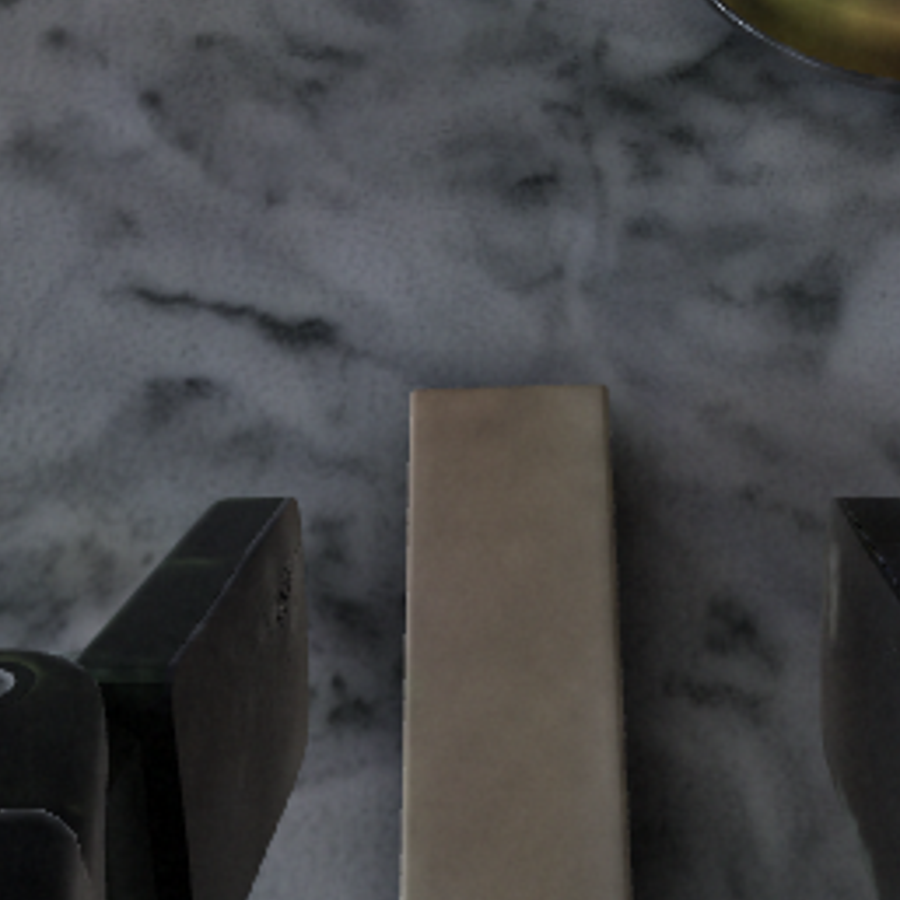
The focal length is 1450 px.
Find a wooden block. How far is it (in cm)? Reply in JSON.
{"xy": [530, 611], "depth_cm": 17.0}
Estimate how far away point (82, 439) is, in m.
0.20
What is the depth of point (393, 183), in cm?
21.4
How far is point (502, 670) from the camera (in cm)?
16.7
